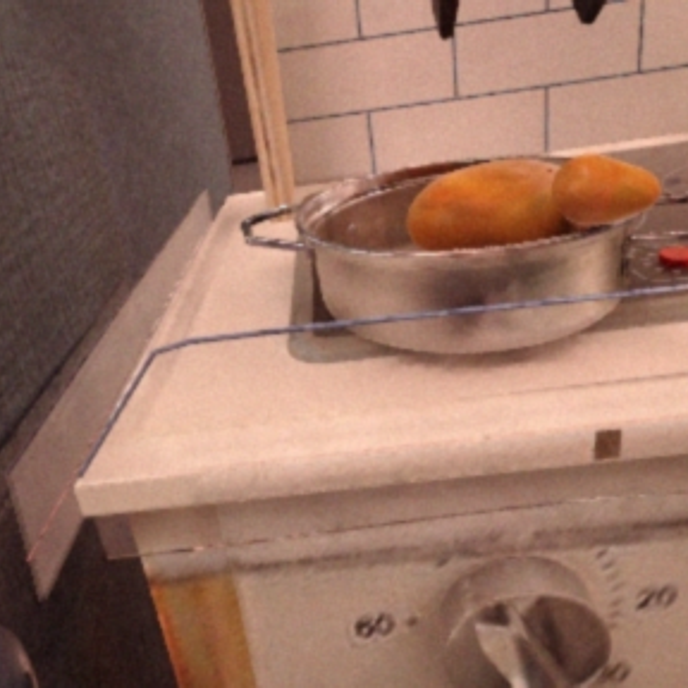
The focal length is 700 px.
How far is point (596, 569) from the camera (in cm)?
18.1
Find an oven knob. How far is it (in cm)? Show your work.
Position in the image: (517, 612)
Edge pixels: (440, 622), (606, 622)
Size in the image = 606 - 440 = 166 px
Real size ~ 4.0 cm
Depth = focal length * real size / size in the image = 700 * 4.0 / 166 = 16.9 cm
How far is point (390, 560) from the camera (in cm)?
18.1
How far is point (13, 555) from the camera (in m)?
0.282
